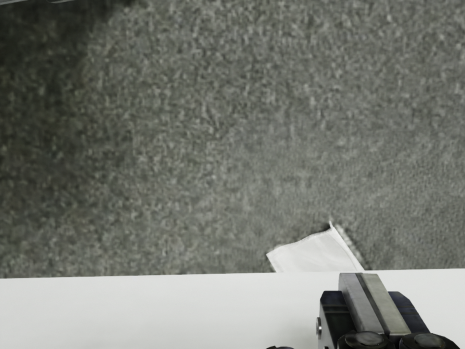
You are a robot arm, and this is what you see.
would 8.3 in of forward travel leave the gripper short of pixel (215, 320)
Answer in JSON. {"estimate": false}
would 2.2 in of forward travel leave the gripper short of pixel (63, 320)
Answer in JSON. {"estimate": true}
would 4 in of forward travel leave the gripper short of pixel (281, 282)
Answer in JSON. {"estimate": true}
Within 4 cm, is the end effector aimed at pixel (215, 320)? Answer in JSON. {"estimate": false}
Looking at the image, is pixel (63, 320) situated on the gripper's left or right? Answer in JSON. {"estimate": "left"}
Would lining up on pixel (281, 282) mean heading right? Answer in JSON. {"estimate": false}
